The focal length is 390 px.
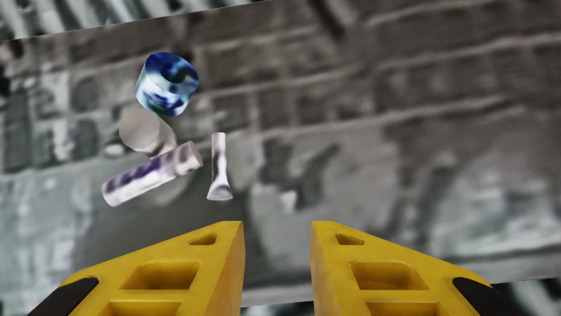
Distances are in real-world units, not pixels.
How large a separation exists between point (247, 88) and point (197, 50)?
2.5 centimetres

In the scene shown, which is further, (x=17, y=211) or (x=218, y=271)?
(x=17, y=211)

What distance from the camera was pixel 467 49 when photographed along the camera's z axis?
13.4 cm

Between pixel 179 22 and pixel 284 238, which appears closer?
pixel 284 238

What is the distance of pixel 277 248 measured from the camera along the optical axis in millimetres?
128

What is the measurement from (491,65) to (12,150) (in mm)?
174

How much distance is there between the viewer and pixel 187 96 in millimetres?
128

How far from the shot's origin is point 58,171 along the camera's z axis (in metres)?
0.142

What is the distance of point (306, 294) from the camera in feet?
0.405

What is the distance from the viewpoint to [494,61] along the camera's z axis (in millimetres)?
132

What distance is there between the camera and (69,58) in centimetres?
15.1

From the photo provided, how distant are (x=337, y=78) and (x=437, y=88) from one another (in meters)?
0.033

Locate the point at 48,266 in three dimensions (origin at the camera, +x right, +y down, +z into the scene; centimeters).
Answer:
(-8.0, 3.7, 13.5)

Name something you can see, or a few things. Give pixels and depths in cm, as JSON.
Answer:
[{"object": "bolt", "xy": [218, 146], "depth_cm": 13.1}, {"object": "short gray cylinder", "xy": [155, 143], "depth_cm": 12.4}, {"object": "short blue hollow cylinder", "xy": [156, 80], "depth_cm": 12.3}]

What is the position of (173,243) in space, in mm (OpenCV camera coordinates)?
(-21, 17, 78)

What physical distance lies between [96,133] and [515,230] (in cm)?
14.5

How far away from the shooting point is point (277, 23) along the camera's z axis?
0.144m

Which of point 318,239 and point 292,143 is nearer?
point 318,239
